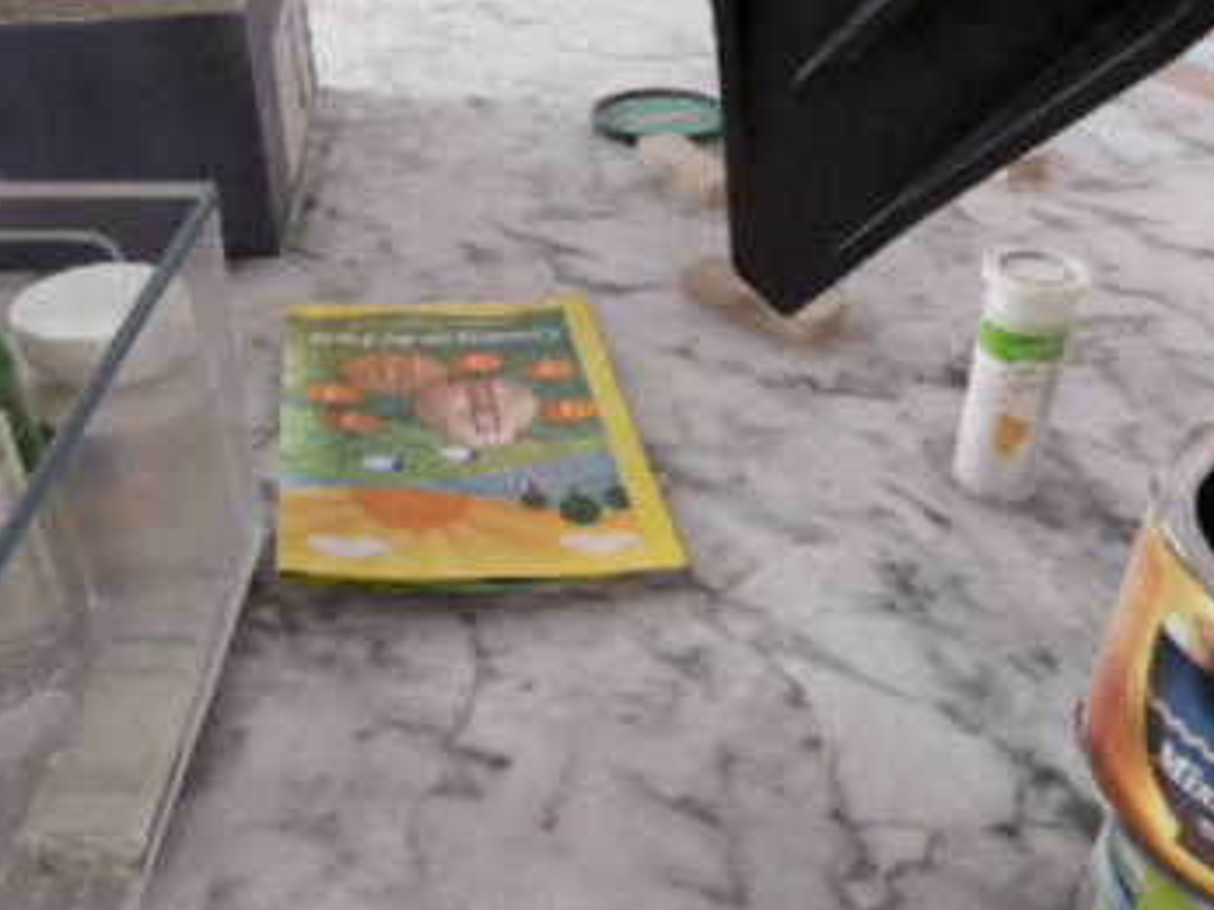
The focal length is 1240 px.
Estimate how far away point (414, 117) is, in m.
0.764
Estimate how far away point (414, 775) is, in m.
0.341
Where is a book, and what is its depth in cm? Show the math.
Location: (547, 446)
Edges: (279, 449), (639, 444)
Apparent size = √((639 - 279)² + (449 - 444)²) = 360 px
True size ≈ 12.9 cm
Depth = focal length × true size / apparent size = 1240 × 12.9 / 360 = 44.4 cm
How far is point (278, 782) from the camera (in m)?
0.339
